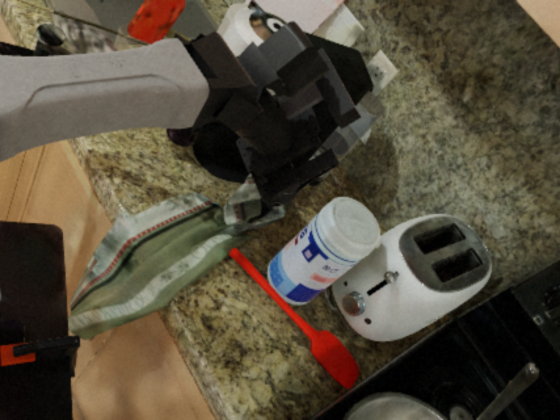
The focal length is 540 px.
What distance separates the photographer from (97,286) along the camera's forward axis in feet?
3.324

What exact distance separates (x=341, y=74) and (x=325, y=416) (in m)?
0.576

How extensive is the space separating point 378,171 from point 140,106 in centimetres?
89.5

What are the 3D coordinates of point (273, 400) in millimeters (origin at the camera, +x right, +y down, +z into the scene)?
(-11, 308, 876)

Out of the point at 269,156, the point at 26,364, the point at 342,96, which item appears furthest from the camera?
the point at 26,364

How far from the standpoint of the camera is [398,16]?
1.146m

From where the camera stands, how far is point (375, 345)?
1058mm

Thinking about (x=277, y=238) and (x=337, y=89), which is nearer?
(x=337, y=89)

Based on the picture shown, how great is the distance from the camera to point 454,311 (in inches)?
47.47

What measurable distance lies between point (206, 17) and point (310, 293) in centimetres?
81.4

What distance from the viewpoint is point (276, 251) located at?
1064 mm

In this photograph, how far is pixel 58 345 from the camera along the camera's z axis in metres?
0.697

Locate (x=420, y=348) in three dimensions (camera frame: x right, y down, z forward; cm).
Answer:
(26.1, 25.8, 102.2)

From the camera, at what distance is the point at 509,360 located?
105.7 centimetres

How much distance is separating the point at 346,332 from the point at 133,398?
47.4 centimetres

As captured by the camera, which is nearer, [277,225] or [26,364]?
[26,364]

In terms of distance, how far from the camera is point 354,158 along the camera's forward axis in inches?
51.30
